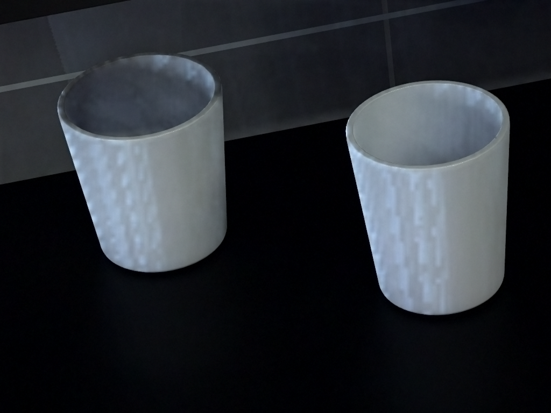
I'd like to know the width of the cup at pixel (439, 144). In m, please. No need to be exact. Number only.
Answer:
0.08
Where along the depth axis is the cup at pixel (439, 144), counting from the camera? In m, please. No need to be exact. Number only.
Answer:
1.17
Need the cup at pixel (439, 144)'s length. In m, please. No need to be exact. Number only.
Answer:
0.12
